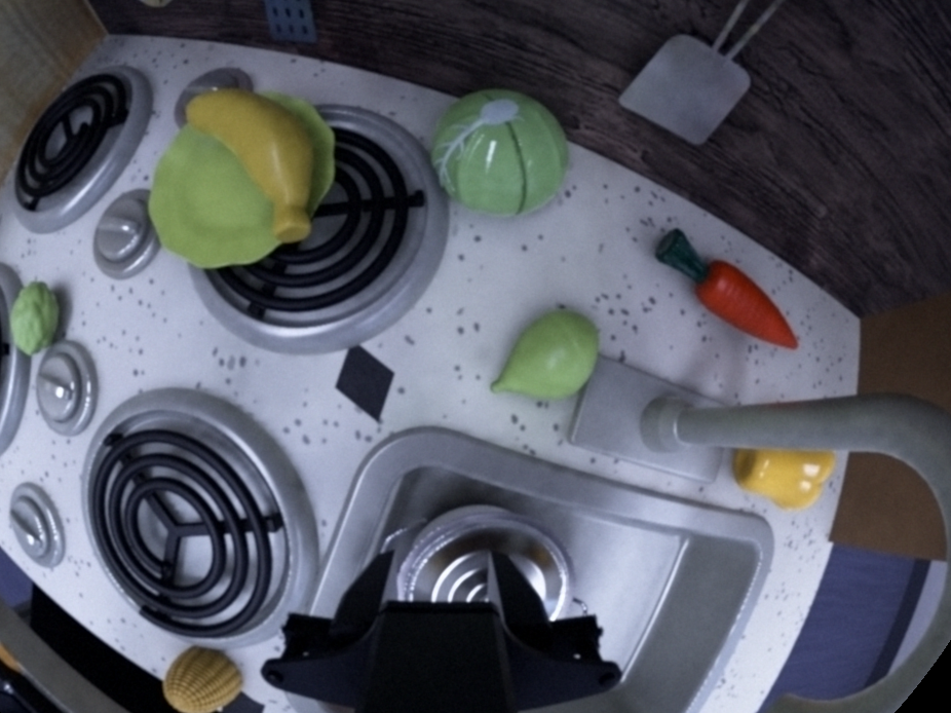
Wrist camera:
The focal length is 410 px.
The gripper is lined up with the carrot located at column 714, row 287 once it moves 0.142 meters to the right and 0.121 meters up.
The gripper is lined up with the green cabbage located at column 505, row 163 once it moves 0.026 meters to the right and 0.169 meters up.
The gripper is lined up with pixel column 773, row 591 once it moves 0.226 meters to the right and 0.084 meters down.
The gripper is lined up with pixel column 648, row 381 once it moves 0.102 meters to the right and 0.073 meters up.
The horizontal offset in the image from the tool tip to pixel column 488, row 545 is 0.022 meters to the right.
In the gripper's forward direction, the gap from the tips to the carrot located at column 714, row 287 measures 0.038 meters.
